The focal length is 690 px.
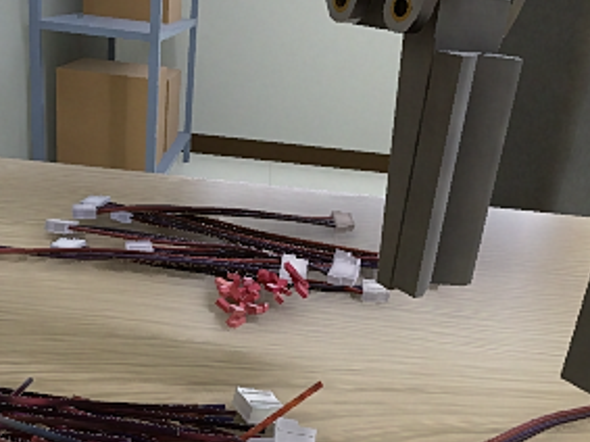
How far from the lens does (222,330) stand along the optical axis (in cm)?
21.2

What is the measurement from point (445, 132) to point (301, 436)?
74 millimetres

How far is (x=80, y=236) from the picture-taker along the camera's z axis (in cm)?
27.4

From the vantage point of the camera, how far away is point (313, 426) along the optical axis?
6.67 inches

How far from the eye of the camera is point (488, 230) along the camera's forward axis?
1.138ft

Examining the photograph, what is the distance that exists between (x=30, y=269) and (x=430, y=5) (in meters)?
0.164

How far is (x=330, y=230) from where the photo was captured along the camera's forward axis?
318mm

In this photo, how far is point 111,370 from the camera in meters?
0.183

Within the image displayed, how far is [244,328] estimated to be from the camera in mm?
216

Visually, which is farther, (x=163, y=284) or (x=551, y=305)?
(x=551, y=305)

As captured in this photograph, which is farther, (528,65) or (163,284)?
(528,65)

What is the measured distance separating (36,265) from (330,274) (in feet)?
0.342

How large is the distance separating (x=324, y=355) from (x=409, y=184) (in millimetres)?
69

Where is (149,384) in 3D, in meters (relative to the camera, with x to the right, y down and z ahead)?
(-0.038, 0.043, 0.179)

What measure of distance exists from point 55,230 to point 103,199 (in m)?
0.035

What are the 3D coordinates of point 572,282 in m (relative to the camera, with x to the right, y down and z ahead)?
(0.116, 0.026, 0.289)

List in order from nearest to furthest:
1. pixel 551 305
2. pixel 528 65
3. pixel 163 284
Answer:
pixel 163 284
pixel 551 305
pixel 528 65

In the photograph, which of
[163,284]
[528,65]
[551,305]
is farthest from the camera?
[528,65]

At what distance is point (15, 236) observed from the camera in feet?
0.874

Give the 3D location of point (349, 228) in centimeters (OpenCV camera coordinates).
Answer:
(2.5, 0.4, 31.7)

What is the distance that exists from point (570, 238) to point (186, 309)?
216mm

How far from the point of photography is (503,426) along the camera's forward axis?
0.179 meters
